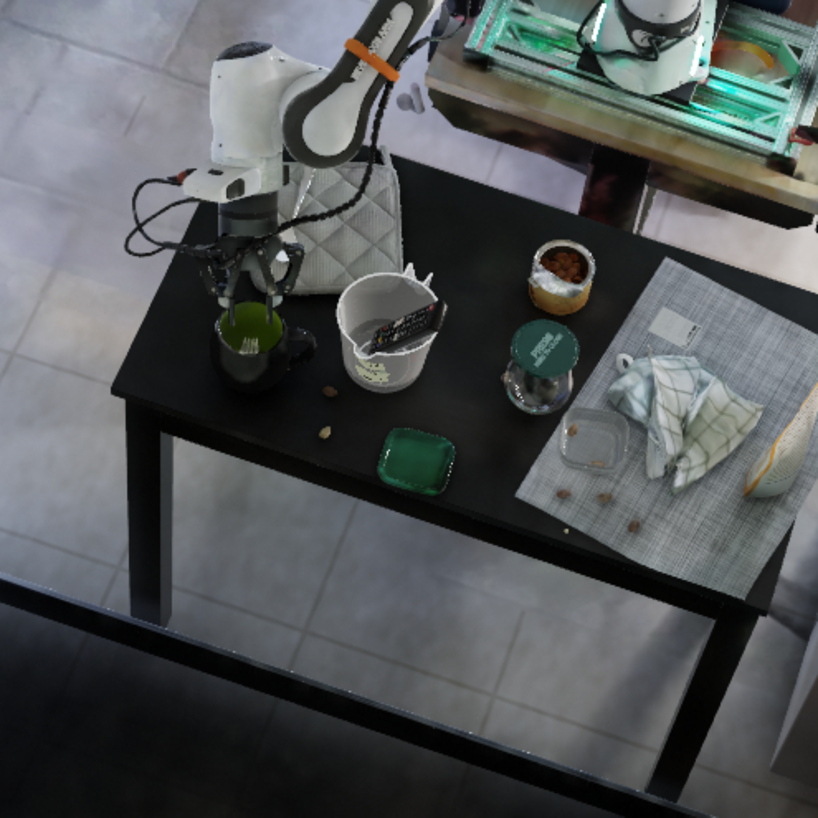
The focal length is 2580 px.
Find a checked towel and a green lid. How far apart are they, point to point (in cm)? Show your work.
Checked towel: pixel (666, 385), depth ~ 341.2 cm
Green lid: pixel (546, 344), depth ~ 334.5 cm
Offset across the image ~ 17.0 cm
Depth offset = 341.2 - 334.5 = 6.7 cm
Total distance = sqrt(offset across the image**2 + depth offset**2) = sqrt(17.0**2 + 6.7**2) = 18.3 cm
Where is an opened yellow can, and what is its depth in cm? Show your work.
Pixel: (542, 288)
Edges: (552, 315), (570, 240)
Span in the image = sqrt((570 - 552)**2 + (315 - 240)**2) = 77 px
Physical span ~ 10.4 cm
Distance from the camera = focal length * physical span / span in the image = 2580 * 10.4 / 77 = 348.5 cm
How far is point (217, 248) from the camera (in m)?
3.220
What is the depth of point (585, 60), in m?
3.700
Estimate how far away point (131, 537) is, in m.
3.740
